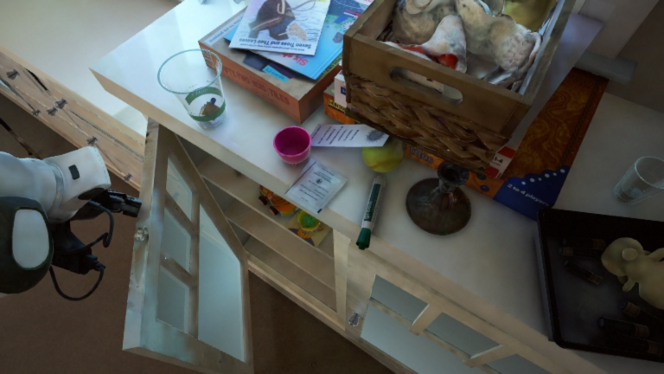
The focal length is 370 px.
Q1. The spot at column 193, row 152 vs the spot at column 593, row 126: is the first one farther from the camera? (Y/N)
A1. Y.

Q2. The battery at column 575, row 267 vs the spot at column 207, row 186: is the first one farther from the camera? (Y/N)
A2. N.

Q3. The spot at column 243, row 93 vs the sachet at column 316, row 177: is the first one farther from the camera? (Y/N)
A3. Y.

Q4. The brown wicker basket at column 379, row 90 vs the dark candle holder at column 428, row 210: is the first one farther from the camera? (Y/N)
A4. N.

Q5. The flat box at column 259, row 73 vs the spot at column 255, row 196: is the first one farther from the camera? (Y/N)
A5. N.

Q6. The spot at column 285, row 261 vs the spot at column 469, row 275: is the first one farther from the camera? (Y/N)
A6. Y.

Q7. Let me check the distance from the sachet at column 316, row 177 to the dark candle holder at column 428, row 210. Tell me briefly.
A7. Estimated: 6.9 in.

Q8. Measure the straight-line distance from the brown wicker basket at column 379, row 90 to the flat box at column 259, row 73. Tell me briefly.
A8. roughly 11.2 in

